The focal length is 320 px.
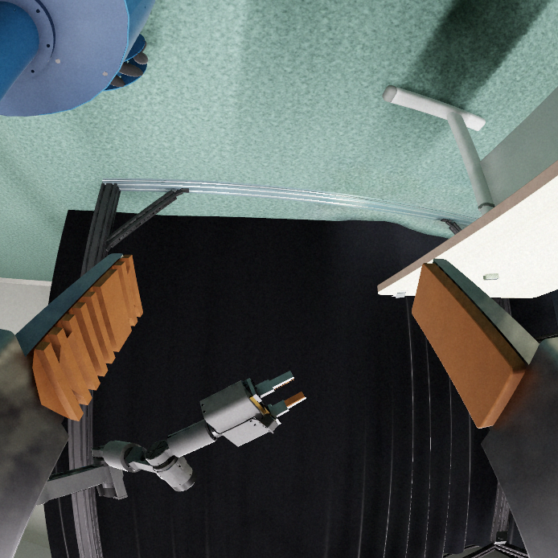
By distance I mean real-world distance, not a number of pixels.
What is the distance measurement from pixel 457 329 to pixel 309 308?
60.36 inches

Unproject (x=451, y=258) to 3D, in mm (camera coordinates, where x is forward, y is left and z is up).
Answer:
(468, -280, 32)

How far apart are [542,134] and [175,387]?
1670 mm

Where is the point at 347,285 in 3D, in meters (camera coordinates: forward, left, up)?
(1.642, -0.357, -0.032)

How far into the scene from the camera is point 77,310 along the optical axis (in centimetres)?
4.8

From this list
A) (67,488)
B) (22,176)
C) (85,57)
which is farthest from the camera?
(22,176)

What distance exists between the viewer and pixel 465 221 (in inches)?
65.83

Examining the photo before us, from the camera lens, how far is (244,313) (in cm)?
155.4

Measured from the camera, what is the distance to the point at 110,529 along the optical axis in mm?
1081

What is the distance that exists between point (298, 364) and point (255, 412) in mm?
1014

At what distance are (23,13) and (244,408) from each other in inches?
32.45

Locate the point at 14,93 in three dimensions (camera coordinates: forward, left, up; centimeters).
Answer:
(48.1, 62.1, 43.7)

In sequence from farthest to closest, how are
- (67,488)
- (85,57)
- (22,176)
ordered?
(22,176), (67,488), (85,57)

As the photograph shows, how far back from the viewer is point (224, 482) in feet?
4.209

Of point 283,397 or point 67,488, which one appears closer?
point 67,488

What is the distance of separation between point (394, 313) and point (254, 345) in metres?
0.731

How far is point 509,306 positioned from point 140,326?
2.000 metres

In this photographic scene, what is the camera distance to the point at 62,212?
60.70 inches

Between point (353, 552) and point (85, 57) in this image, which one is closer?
point (85, 57)

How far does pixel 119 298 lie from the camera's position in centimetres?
6.3

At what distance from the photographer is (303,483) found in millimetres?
1313

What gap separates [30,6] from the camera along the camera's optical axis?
294mm
